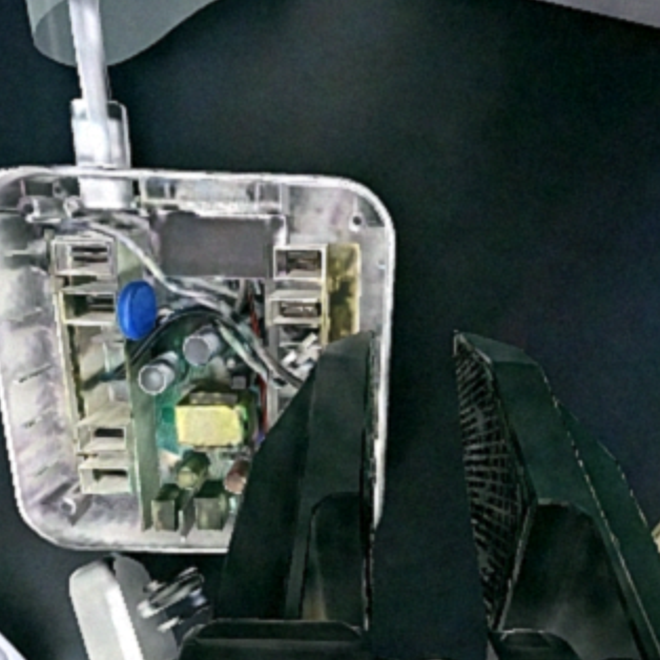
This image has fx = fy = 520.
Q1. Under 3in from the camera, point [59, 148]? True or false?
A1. False.

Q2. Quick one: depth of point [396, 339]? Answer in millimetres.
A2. Approx. 157mm.

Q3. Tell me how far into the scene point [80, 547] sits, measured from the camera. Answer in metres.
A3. Approx. 0.147m.

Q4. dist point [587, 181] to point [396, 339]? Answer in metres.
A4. Approx. 0.071m.

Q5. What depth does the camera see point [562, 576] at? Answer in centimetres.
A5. Approx. 5.3cm.

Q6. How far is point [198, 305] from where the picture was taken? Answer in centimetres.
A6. Approx. 14.0cm.

